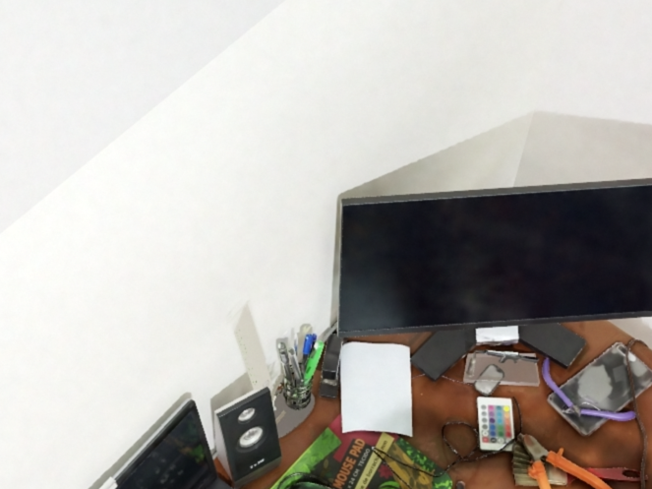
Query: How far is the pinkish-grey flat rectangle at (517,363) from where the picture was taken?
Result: 1.75m
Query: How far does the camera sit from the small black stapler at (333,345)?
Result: 1.72m
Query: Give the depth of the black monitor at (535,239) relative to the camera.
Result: 1.55m
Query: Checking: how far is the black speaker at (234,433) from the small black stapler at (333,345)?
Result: 0.27m
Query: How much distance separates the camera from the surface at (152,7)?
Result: 0.94m
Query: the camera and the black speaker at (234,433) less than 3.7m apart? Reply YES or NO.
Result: YES
